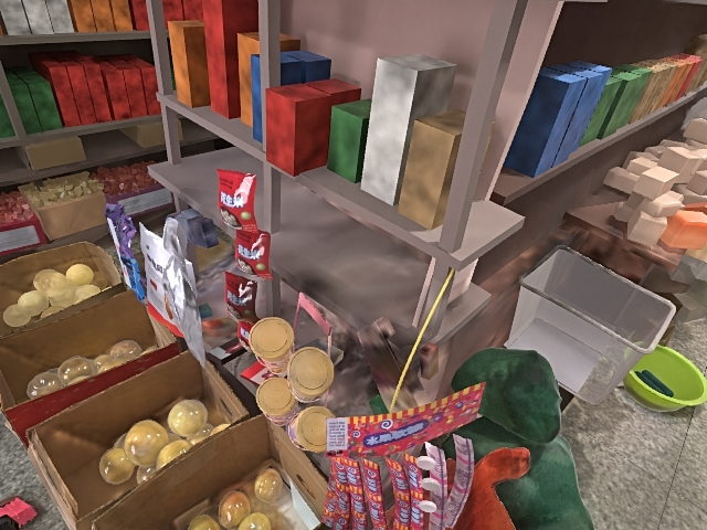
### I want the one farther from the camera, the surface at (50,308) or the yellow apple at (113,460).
The surface at (50,308)

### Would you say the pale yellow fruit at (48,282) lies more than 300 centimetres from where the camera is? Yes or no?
No

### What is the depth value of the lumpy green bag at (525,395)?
~117.1 centimetres

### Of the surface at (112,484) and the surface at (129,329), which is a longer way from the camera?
The surface at (129,329)

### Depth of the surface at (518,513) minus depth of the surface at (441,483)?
~43.5 centimetres

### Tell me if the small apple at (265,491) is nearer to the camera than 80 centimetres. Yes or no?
No

